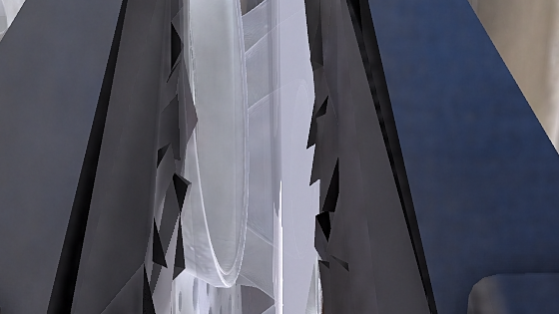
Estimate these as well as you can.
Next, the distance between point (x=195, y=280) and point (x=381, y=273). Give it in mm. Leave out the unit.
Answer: 816
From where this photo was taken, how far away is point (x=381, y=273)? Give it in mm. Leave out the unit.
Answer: 38
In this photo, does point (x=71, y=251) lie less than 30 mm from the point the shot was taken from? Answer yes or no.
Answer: no
